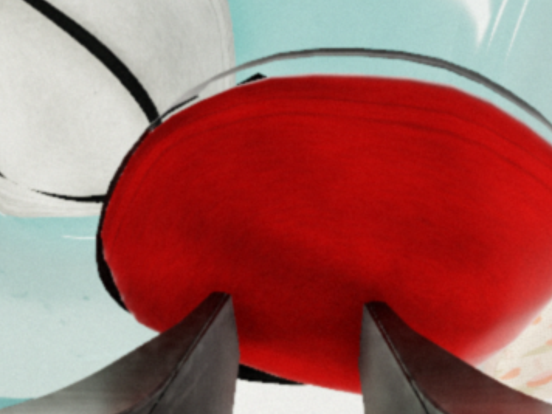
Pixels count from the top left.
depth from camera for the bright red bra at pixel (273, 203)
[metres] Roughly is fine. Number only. 0.11
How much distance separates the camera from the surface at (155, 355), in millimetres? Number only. 90
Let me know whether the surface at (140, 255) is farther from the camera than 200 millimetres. nope
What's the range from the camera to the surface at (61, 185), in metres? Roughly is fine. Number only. 0.24
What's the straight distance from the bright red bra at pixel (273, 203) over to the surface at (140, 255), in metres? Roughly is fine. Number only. 0.03
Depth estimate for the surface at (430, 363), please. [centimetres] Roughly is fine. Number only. 8
